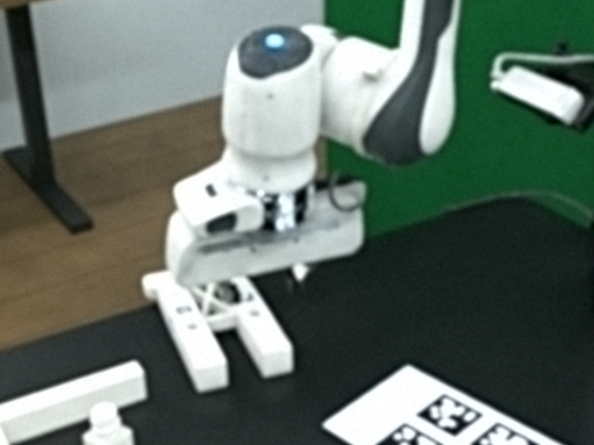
Q: From pixel x=587, y=44, how far is the white square-bodied block seen at x=106, y=437? (in centimeters)
A: about 120 centimetres
Q: From pixel x=81, y=239, how far is pixel x=444, y=358? (in centimeters)
A: about 189 centimetres
Q: From pixel x=453, y=367, how far is pixel x=213, y=173? (in centimeters)
A: about 32 centimetres
